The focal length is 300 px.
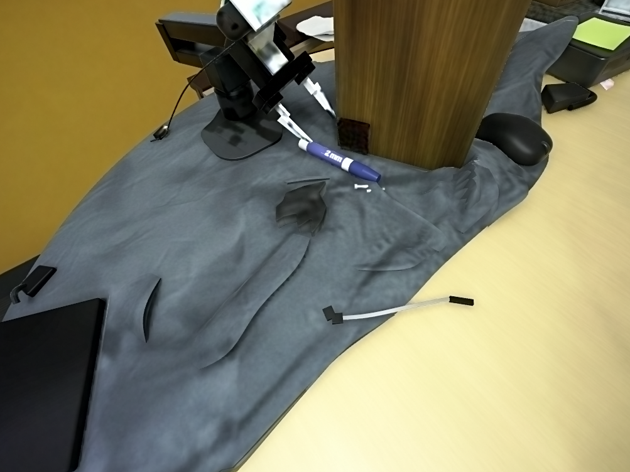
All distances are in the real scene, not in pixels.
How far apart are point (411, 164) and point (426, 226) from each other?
0.373ft

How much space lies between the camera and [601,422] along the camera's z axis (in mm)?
234

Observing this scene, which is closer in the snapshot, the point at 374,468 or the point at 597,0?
the point at 374,468

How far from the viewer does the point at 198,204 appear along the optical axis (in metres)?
0.395

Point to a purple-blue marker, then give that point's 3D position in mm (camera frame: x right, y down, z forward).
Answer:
(311, 147), at (-5, -125, 425)

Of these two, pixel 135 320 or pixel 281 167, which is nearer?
pixel 135 320

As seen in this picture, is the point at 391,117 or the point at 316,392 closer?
the point at 316,392

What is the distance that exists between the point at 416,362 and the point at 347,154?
0.922ft

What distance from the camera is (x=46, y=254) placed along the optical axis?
0.375 metres

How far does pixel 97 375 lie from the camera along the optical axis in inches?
11.13

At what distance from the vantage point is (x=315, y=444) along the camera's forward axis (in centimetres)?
24.3

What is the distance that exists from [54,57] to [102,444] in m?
1.057

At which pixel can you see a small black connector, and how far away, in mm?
(329, 316), 294 mm

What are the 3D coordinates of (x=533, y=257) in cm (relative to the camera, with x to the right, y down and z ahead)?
(22.9, 2.2, 31.6)

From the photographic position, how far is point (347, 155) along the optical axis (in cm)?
42.6

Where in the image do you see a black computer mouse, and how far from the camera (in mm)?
(524,142), 374 mm

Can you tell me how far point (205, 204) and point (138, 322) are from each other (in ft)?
0.532

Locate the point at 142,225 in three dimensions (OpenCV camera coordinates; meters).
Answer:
(-0.217, -0.013, 0.377)

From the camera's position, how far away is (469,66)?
285 millimetres

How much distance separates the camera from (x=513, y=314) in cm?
28.5
